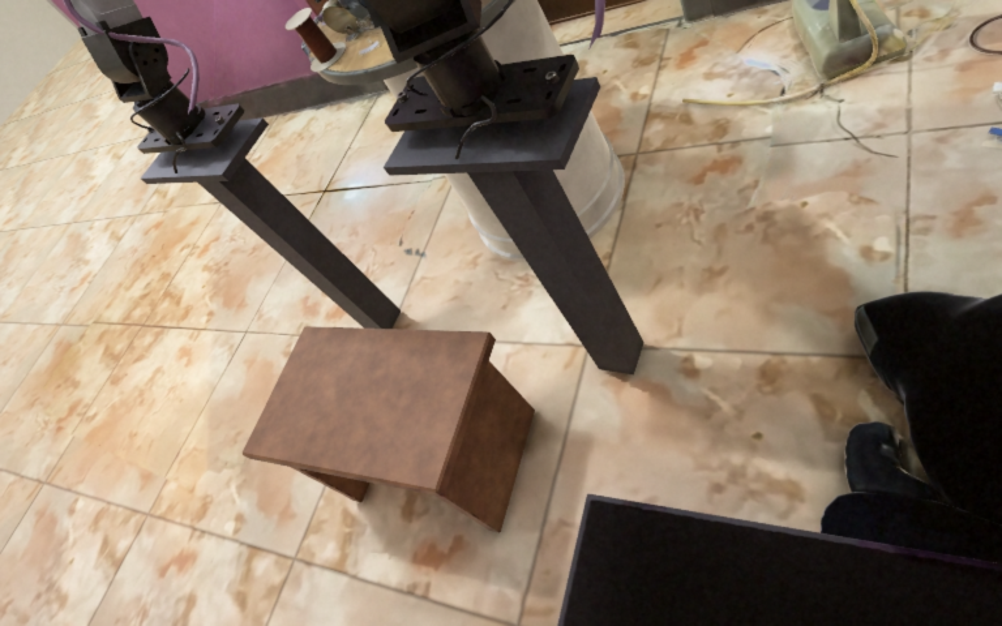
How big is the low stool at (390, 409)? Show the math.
Physical size ~ 37.5 cm
Endpoints: (275, 384), (526, 439)
Size in pixels = sqrt((526 - 275)**2 + (439 - 384)**2) = 257 px
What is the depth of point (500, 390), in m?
0.884
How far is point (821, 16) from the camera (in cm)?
109.8
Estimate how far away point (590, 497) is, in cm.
75.4
